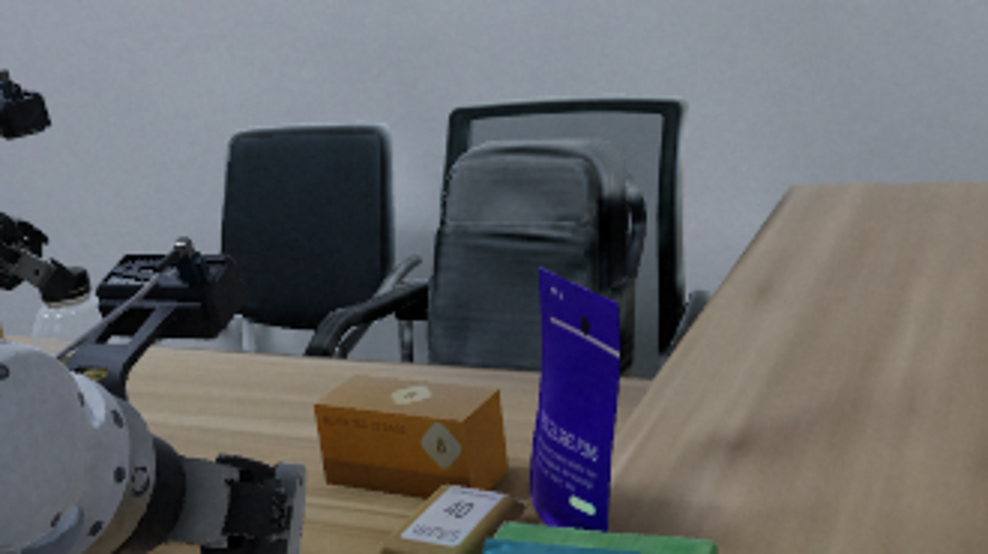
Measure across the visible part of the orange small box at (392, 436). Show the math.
Physical span ≈ 16.8 cm
Edge pixels: (317, 429), (505, 448)
Apparent span = √((505 − 317)² + (448 − 429)²) = 189 px
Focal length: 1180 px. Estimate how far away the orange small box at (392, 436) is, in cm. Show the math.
Distance from the camera = focal length × physical span / apparent span = 1180 × 16.8 / 189 = 104.9 cm
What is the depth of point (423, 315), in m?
2.09
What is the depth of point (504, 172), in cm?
191.6
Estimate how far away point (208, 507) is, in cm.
53.4
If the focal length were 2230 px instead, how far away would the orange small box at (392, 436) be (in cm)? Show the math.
Distance from the camera = focal length × physical span / apparent span = 2230 × 16.8 / 189 = 198.2 cm
